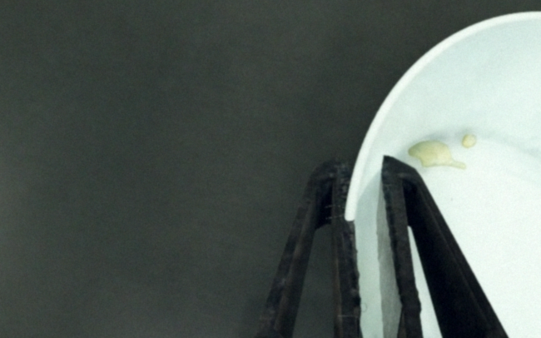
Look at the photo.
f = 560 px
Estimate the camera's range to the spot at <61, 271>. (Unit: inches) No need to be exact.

6 in

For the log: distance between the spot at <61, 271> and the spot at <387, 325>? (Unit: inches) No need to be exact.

4 in

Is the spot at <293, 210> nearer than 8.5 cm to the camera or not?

no

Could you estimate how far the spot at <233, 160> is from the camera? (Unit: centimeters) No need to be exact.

17 cm

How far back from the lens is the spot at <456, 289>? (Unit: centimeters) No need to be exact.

9 cm

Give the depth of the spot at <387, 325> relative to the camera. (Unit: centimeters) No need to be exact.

9 cm

